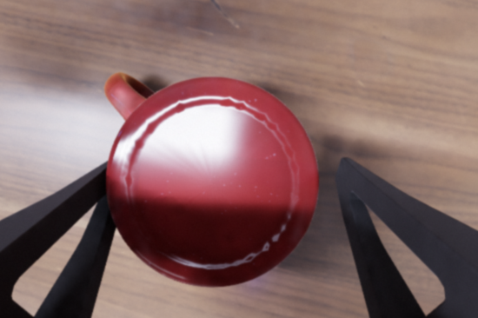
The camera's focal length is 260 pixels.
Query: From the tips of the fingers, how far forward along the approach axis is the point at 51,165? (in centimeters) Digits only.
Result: 4.3
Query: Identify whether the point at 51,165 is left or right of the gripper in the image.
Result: left
